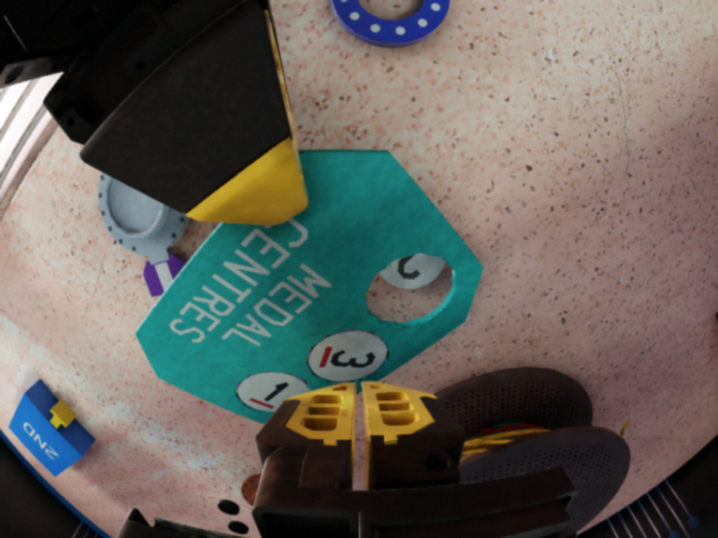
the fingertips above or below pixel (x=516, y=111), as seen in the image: below
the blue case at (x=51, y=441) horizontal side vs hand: left
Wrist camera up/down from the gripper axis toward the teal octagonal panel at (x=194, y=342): up
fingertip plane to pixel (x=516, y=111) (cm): 6
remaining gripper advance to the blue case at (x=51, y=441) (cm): 4
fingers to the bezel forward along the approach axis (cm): 5
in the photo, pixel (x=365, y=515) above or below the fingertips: below
